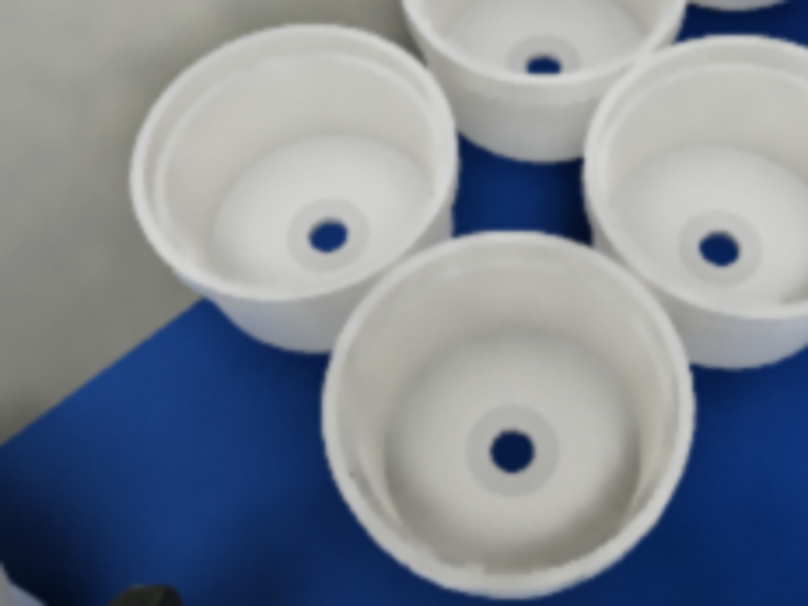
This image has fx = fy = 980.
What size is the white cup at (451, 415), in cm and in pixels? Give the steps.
Actual size ≈ 5.0 cm
Edges: (321, 415), (691, 415)
Apparent size = 691 − 321 = 370 px
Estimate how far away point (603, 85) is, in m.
0.16
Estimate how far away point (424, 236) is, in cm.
14.7
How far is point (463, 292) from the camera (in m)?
0.15
